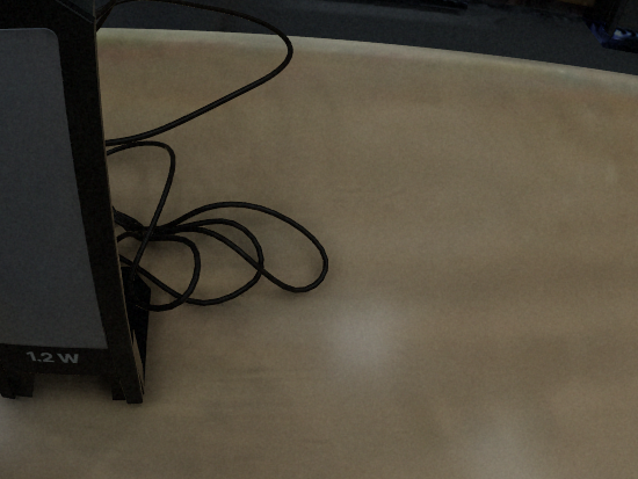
Looking at pixel column 1, row 215 and the coiled black cable at column 128, row 220, what sits nearer the lens is pixel column 1, row 215.
From the lens, the black speaker cable at column 130, row 139 is about 10.5in away.
In camera coordinates, pixel column 361, row 101 has a depth of 15.5in.
Between pixel column 260, row 469 and pixel column 323, row 74, the greater distance from the camera belongs to pixel column 323, row 74.
Relative to the camera, pixel column 353, row 213 sits at a depth of 13.0in.
A string stretched from the black speaker cable at column 130, row 139 to the coiled black cable at column 128, row 220 would measure 2.0in.
Pixel column 491, row 459 sits 9.8in from the camera.
